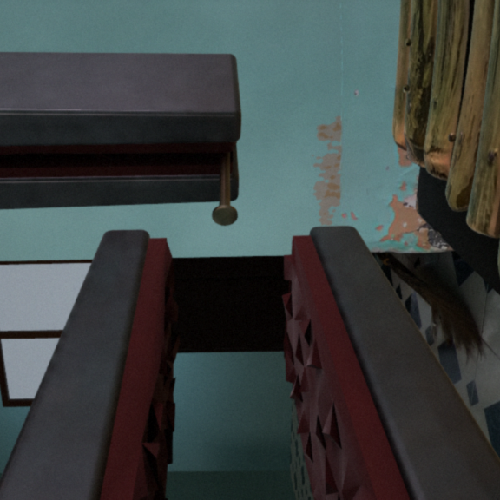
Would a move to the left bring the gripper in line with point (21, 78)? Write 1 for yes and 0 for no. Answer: 1
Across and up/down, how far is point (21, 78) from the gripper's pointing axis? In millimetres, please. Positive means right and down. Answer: -31, -20
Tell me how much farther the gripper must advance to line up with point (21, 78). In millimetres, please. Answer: 31
